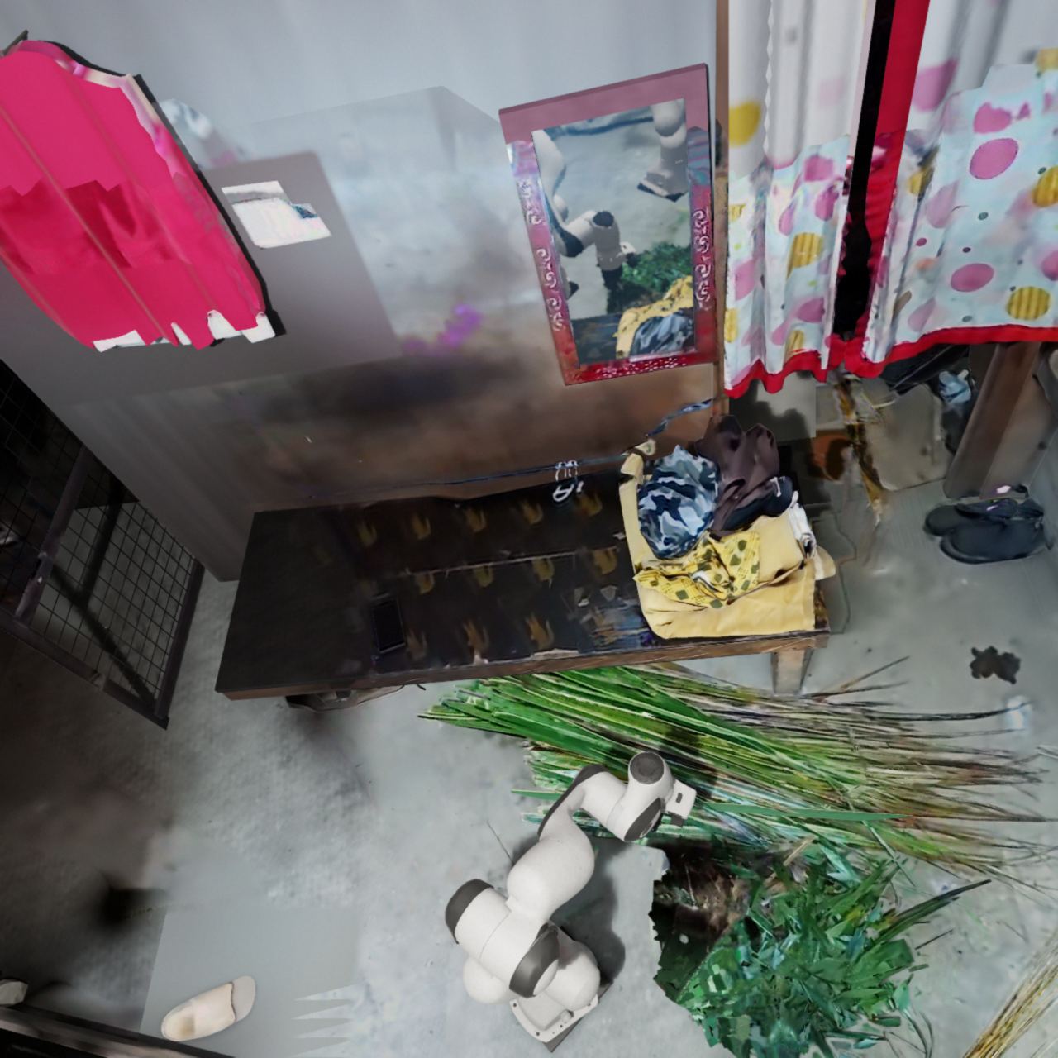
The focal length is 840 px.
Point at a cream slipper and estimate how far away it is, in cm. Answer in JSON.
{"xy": [193, 1015], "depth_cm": 208.1}
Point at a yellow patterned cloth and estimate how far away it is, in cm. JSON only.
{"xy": [702, 579], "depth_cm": 189.8}
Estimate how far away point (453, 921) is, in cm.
143.8
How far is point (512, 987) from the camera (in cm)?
137.8
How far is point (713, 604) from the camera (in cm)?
191.6
